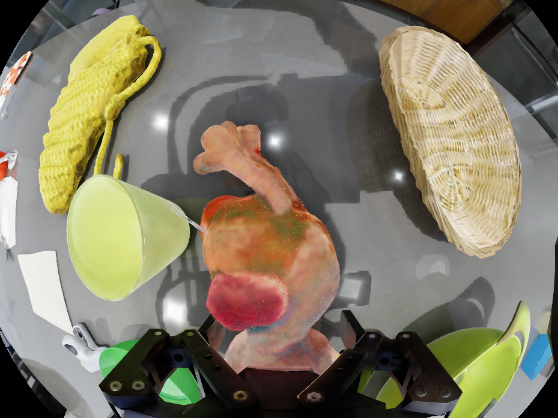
Operator: At what distance from the camera does point (118, 37) appear?
[A] 16.2 centimeters [B] 32.5 centimeters [C] 8.1 centimeters
Robot: [A]
Operator: Which is nearest the camera out of the yellow knitted cloth @ (115, 53) and point (293, 303)?
[A] point (293, 303) [B] the yellow knitted cloth @ (115, 53)
Robot: [A]
Operator: Looking at this photo, what's the depth of the wicker basket @ (443, 90)?
[A] 26.2 centimeters [B] 16.8 centimeters
Robot: [B]
Operator: Can you tell if the off-white napkin @ (48, 261) is more than 40 centimeters away from the camera?
[A] Yes [B] No
Robot: [B]
Operator: Distance of point (118, 37) relative to the wicker basket @ (443, 90)?
[A] 84.8 centimeters [B] 19.7 centimeters [C] 40.9 centimeters
Robot: [C]
Operator: The yellow cup @ (128, 225) or point (260, 196): which one is farther away from the camera?
[A] the yellow cup @ (128, 225) [B] point (260, 196)
Robot: [A]
Operator: Tell me the distance between the camera and point (133, 387).
[A] 8.5 centimeters [B] 2.8 centimeters [C] 4.9 centimeters [D] 14.8 centimeters
Robot: [C]
